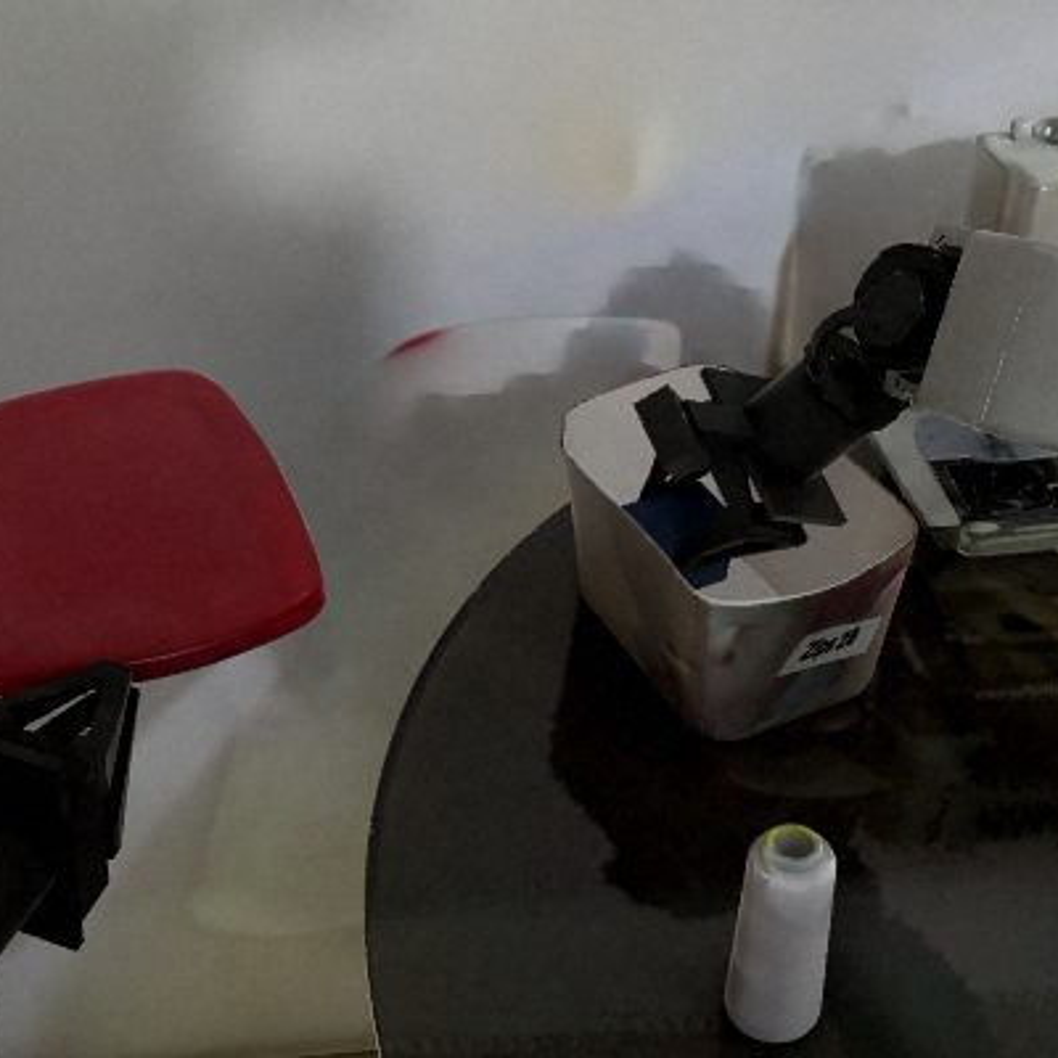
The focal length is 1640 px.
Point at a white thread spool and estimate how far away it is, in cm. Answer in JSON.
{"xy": [792, 927], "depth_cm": 73.4}
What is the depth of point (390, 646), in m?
1.384
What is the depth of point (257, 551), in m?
0.774
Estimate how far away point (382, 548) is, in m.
1.321
